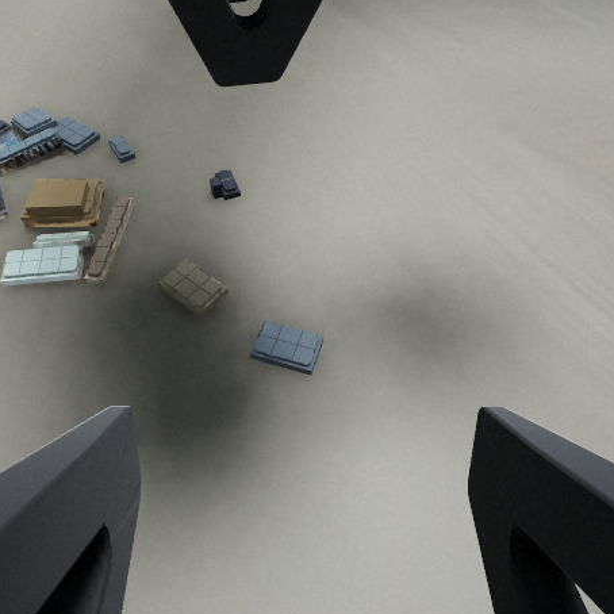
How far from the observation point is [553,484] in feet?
0.199

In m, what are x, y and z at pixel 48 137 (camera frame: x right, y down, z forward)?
(-0.125, -0.082, 0.292)

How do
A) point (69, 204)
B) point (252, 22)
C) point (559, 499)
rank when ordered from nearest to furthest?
point (559, 499) < point (252, 22) < point (69, 204)

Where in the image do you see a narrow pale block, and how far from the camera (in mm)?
(84, 235), 260 mm

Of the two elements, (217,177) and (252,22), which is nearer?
(252,22)

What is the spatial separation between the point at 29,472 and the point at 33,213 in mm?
235

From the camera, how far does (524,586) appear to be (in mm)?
70

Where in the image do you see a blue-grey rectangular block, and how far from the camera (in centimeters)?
(76, 145), 29.8 centimeters

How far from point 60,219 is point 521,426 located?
242 millimetres

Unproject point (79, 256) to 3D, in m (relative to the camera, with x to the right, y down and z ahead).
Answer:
(-0.096, -0.021, 0.258)

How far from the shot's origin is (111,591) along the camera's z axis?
71mm

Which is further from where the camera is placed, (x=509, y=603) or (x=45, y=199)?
(x=45, y=199)

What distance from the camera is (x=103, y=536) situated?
70 millimetres

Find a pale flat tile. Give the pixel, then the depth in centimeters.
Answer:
(19, 264), 25.3 centimeters

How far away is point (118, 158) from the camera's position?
11.70 inches

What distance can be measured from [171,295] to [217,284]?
20 mm

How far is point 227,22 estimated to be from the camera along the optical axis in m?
0.118

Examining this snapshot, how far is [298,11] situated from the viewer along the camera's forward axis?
120mm

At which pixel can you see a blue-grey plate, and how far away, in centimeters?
(300, 344), 23.3 centimeters

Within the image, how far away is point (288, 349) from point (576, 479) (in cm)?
17.7

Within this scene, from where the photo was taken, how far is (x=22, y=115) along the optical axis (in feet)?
1.011

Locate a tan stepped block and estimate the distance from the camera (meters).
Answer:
(73, 194), 0.266 meters
